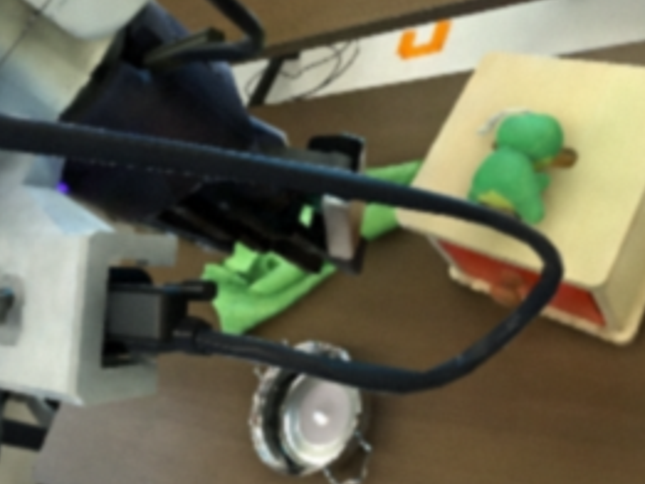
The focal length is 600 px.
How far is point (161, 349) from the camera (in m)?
0.127
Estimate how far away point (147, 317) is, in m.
0.124
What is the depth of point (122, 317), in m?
0.128
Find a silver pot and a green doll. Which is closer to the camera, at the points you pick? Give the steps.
Silver pot: pixel (290, 438), depth ≈ 49.0 cm
Green doll: pixel (497, 183), depth ≈ 35.3 cm
Depths: 35.3 < 49.0
Closer to the camera: green doll
